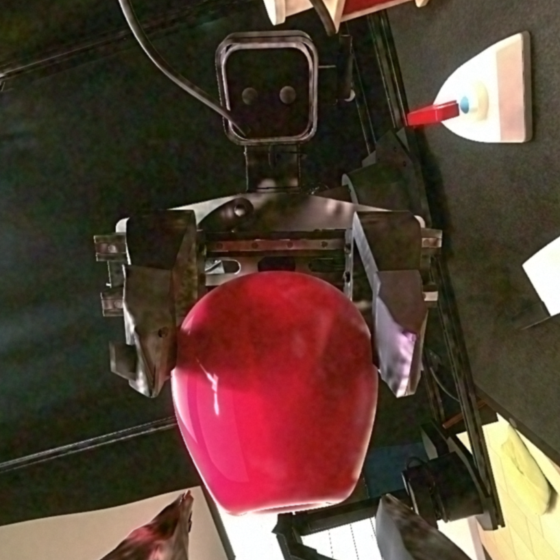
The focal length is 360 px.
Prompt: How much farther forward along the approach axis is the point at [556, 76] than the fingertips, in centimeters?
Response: 17.9

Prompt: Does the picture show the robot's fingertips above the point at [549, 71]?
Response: No

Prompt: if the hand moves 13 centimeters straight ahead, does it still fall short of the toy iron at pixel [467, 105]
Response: Yes

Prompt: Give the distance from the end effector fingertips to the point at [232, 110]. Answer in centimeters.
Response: 16.8

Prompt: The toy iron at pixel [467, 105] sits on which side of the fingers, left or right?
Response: right

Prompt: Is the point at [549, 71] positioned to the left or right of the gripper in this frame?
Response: right

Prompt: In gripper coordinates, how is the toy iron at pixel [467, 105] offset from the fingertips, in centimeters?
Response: right: 15.5, then up: 18.9, then forward: 23.3

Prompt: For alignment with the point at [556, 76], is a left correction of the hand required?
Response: No

